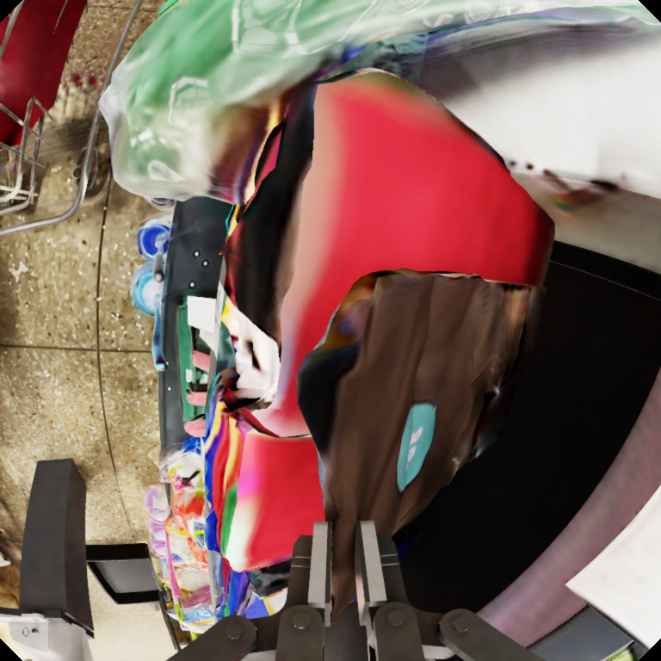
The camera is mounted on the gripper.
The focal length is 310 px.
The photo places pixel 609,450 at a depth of 0.281 m.
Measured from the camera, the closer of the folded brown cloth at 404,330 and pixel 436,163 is the folded brown cloth at 404,330.
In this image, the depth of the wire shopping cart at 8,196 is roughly 0.128 m.
